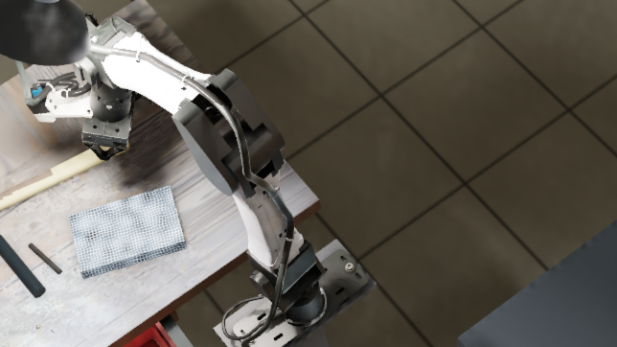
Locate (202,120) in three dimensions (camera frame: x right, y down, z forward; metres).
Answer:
(-0.124, -0.062, 1.616)

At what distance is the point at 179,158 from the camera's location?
2134 millimetres

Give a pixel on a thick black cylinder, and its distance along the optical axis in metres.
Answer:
[2,245], 2.064 metres

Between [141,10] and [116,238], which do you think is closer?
[116,238]

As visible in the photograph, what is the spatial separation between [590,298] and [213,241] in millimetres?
676

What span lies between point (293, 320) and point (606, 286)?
0.646m

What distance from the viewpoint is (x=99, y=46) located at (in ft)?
5.679

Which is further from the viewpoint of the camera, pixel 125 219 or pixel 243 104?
pixel 125 219

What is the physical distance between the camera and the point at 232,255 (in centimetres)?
204.1

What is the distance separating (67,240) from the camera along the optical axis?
6.832ft

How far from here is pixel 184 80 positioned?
5.389ft

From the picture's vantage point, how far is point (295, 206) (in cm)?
207.1

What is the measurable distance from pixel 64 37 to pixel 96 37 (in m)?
0.193

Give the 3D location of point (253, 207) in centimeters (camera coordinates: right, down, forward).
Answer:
(-6.8, 4.2, 171.7)

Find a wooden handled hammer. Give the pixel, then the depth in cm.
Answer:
(15, 193), 210.9 cm

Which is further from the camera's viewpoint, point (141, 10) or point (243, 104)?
point (141, 10)

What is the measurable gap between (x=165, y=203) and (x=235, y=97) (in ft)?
1.588

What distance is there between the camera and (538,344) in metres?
2.292

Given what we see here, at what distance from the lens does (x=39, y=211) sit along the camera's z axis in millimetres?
2113
